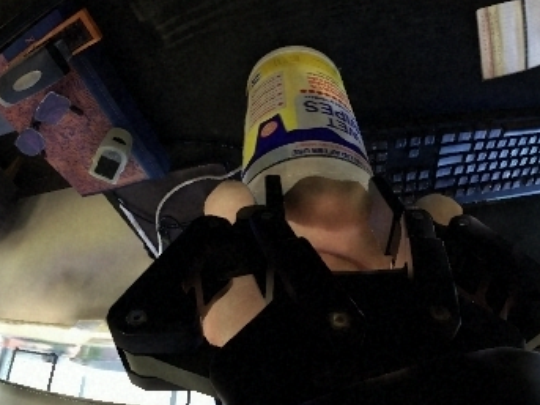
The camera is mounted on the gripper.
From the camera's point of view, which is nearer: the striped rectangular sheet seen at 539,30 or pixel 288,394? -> Pixel 288,394.
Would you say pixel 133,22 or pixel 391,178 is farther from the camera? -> Pixel 391,178.
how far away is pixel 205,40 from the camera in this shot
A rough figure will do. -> 14 inches.
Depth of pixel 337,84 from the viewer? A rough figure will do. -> 13 inches.
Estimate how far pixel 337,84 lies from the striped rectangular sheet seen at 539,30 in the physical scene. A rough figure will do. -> 11 inches.
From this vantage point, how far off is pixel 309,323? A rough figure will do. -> 3 inches.
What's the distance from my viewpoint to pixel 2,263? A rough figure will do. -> 46 inches.
